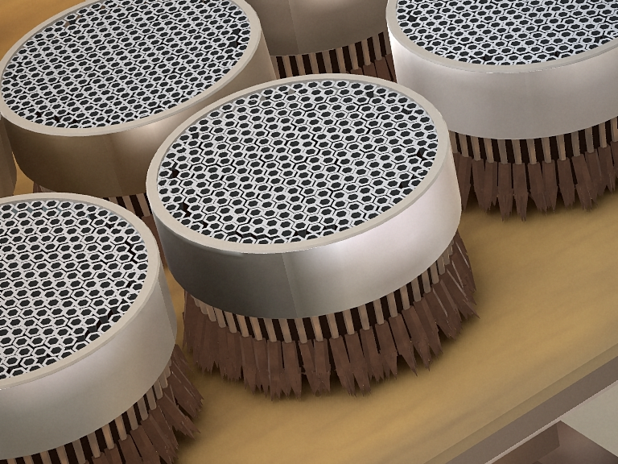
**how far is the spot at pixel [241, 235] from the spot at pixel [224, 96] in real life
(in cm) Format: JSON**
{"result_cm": 7.8}

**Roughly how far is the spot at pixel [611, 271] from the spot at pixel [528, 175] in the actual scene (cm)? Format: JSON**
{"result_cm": 4.8}

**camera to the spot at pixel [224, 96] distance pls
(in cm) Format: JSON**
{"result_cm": 71.2}

